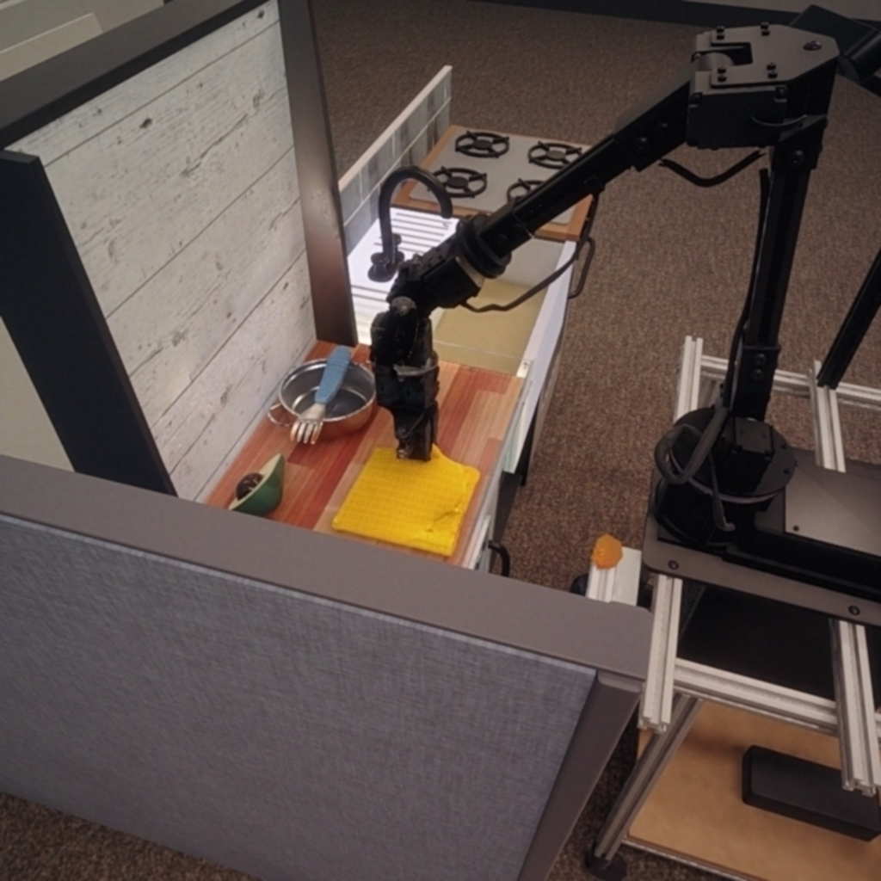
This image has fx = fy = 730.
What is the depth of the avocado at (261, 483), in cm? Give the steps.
Actual size ≈ 3.8 cm
Opposite edges: (240, 478), (283, 488)
Apparent size = √((283 - 240)² + (488 - 478)²) = 44 px
Depth = focal length · actual size / apparent size = 730 · 3.8 / 44 = 63.0 cm
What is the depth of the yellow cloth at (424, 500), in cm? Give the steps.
Actual size ≈ 10.6 cm
Opposite edges: (358, 477), (463, 515)
Apparent size = √((463 - 358)² + (515 - 477)²) = 112 px
Depth = focal length · actual size / apparent size = 730 · 10.6 / 112 = 69.1 cm
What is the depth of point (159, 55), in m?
0.472
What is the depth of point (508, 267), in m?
1.081
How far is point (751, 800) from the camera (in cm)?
81.2
